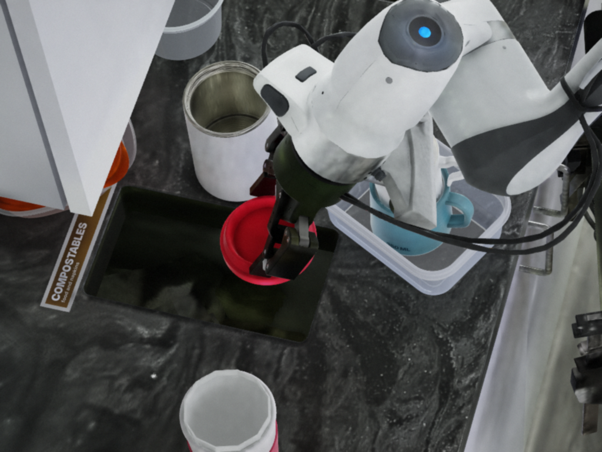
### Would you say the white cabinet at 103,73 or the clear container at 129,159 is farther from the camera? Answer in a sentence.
Given the white cabinet at 103,73 and the clear container at 129,159, the farther one from the lens is the clear container.

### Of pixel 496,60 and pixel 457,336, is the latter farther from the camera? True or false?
True

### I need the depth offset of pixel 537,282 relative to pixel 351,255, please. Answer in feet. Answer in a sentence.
Seen from the camera, pixel 537,282 lies further off than pixel 351,255 by about 1.6 feet.

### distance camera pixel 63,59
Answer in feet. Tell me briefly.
The picture puts pixel 63,59 at a depth of 5.5 feet.

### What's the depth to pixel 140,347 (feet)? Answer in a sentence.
The estimated depth of pixel 140,347 from the camera is 7.5 feet.

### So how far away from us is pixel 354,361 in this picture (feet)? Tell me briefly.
The distance between the lens and pixel 354,361 is 7.5 feet.

